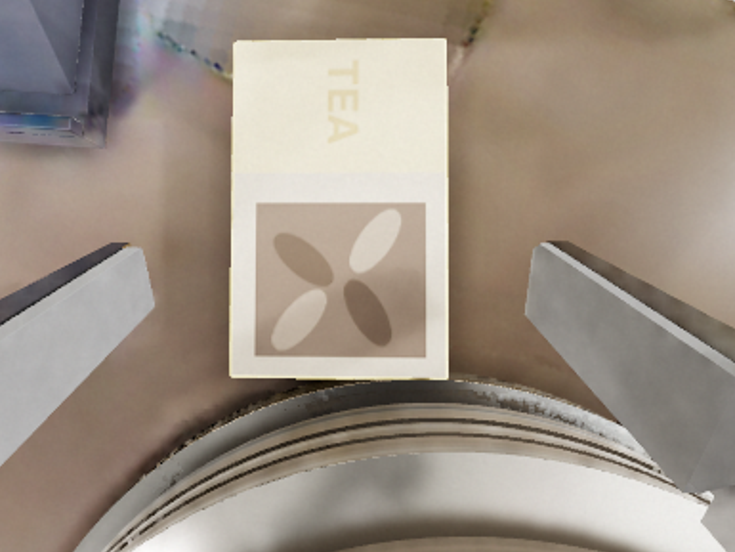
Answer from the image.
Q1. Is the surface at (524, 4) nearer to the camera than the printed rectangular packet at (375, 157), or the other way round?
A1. printed rectangular packet at (375, 157)

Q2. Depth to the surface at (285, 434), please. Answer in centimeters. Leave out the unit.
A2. 9.9

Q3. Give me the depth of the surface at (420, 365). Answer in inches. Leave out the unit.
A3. 3.8

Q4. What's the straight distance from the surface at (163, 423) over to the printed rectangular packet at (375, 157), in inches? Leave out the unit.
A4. 4.1

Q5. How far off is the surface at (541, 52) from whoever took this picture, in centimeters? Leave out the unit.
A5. 12.2

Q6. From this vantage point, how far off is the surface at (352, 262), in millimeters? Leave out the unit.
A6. 96

